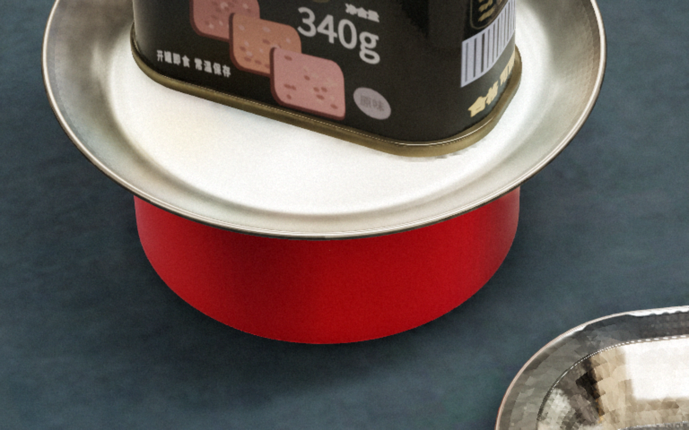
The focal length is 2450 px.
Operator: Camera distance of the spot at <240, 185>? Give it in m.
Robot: 0.585
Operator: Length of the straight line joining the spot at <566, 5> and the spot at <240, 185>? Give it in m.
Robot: 0.100
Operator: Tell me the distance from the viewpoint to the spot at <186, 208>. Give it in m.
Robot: 0.567
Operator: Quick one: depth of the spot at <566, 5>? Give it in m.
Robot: 0.621
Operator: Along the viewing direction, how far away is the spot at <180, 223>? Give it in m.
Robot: 0.601
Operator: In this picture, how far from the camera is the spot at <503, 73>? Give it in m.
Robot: 0.594
